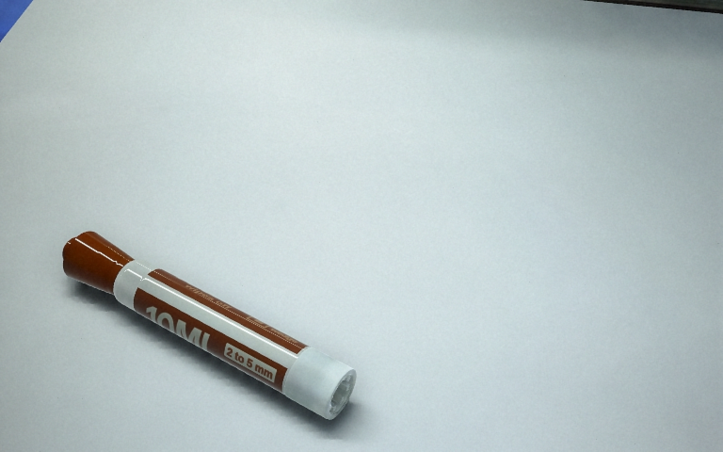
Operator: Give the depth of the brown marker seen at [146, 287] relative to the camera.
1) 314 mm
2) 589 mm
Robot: 1
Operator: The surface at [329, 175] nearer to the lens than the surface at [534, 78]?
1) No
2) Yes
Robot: 2
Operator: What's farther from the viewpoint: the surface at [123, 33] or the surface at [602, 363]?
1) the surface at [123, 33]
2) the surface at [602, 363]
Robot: 1
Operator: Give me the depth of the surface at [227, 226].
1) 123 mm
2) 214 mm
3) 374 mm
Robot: 3
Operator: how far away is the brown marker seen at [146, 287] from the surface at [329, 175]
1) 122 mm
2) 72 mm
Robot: 1
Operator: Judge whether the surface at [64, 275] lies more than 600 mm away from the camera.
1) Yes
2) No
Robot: 2
